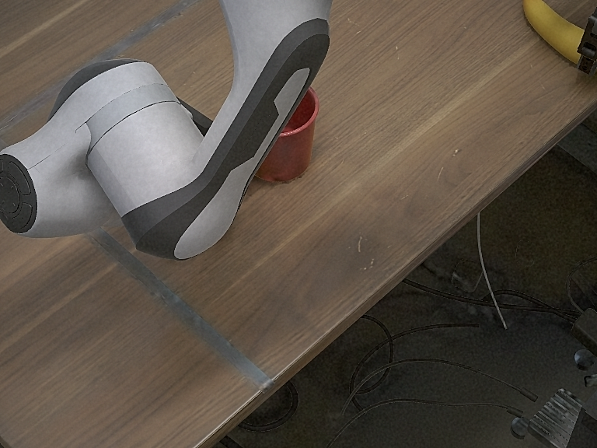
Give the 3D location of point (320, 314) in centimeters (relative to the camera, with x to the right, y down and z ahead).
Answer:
(2.3, 9.2, 122.7)

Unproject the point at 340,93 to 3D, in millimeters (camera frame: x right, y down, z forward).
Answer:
(49, -154, 1423)

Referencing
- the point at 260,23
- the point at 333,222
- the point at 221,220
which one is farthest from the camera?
the point at 333,222

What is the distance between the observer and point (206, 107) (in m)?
1.408

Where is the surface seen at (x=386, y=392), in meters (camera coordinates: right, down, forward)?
(0.159, 0.303, 2.174)

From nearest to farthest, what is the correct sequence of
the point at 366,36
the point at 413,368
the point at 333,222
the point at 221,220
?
the point at 221,220, the point at 333,222, the point at 366,36, the point at 413,368

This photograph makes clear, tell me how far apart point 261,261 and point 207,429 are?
204mm

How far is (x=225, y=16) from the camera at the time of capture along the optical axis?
899 millimetres

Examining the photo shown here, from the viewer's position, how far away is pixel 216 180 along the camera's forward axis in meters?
0.953

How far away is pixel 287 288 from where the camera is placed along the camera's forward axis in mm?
1248

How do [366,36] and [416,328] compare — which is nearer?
[366,36]

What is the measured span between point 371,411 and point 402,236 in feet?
3.008

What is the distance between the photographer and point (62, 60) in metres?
1.456

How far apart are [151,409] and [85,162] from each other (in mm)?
272

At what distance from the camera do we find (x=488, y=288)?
2.318 metres

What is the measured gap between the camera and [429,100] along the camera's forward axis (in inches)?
55.77

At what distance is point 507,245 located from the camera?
238.3 centimetres

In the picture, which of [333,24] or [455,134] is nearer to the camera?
[455,134]

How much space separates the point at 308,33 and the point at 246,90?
0.214 feet

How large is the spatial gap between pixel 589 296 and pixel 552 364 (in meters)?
0.170

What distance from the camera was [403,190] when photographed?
4.364ft

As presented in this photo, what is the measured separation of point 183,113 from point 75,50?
49.5cm

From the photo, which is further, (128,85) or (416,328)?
(416,328)
